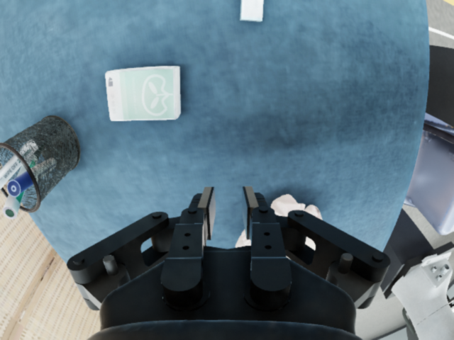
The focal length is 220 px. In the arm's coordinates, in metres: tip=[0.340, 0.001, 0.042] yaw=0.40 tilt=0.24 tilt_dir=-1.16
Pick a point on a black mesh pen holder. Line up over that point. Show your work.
Black mesh pen holder: pixel (70, 148)
Spot straight below the gripper: (228, 143)
Offset right in the picture: about -0.193 m
Offset up in the picture: about 0.012 m, after correcting for the viewing angle (in raw pixels, the point is below the landing spot)
Picture right, in the arm's axes = (cos(yaw), sin(yaw)) = (cos(0.40), sin(0.40)) = (0.921, 0.389)
Picture up, in the arm's axes = (-sin(yaw), cos(yaw)) = (-0.389, 0.921)
Move = offset right * picture right + offset up * picture up = -0.193 * (0.921, 0.389) + 0.012 * (-0.389, 0.921) = (-0.182, -0.064) m
Target = tip + move = (0.340, 0.001) + (-0.182, -0.064) = (0.158, -0.063) m
Distance to move = sqrt((-0.182)^2 + (-0.064)^2) = 0.193 m
Lined up before moving (within 0.02 m)? 0.193 >= 0.02, so no
